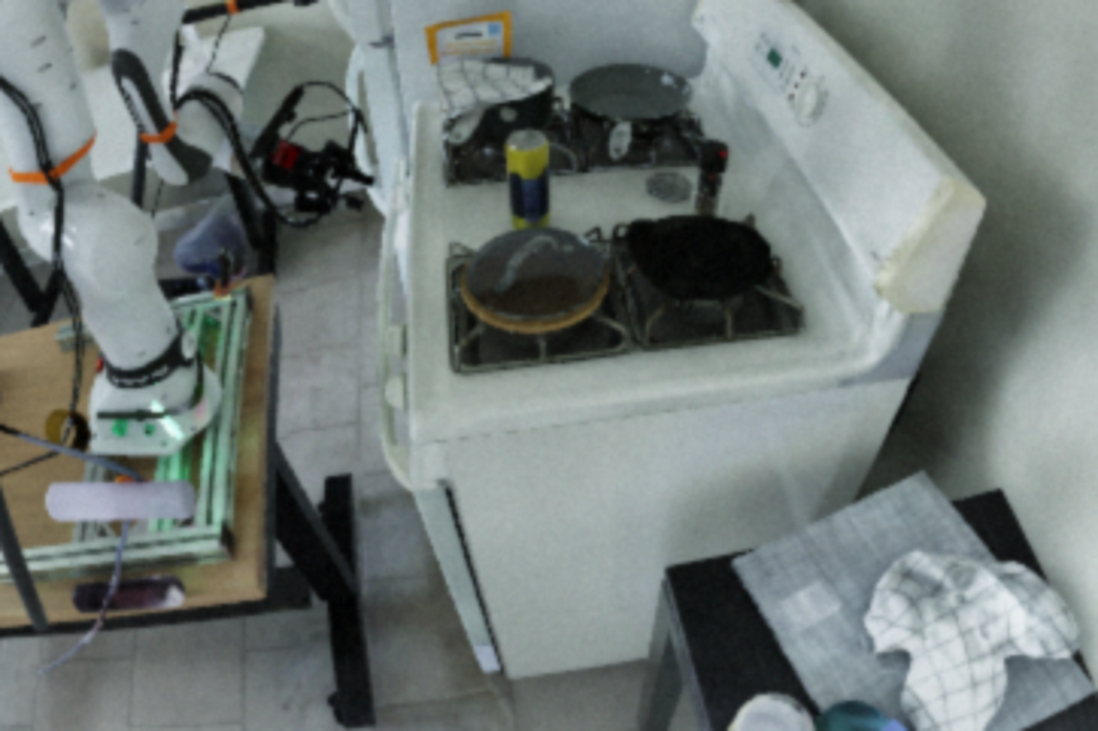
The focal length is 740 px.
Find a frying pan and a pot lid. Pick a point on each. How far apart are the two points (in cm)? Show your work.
Frying pan: pixel (659, 92), depth ≈ 121.8 cm
Pot lid: pixel (547, 286), depth ≈ 85.6 cm
Gap in the image plane ≈ 42.7 cm
Depth gap = 121.8 − 85.6 = 36.2 cm
Distance = √(gap in the image plane² + depth gap²) = √(42.7² + 36.2²) = 56.0 cm
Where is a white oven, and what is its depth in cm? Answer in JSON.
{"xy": [429, 498], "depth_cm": 91.8}
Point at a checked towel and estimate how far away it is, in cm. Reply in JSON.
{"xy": [993, 605], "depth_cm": 74.7}
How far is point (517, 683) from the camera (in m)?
1.479
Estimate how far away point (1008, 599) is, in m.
0.761
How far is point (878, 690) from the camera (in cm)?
75.4
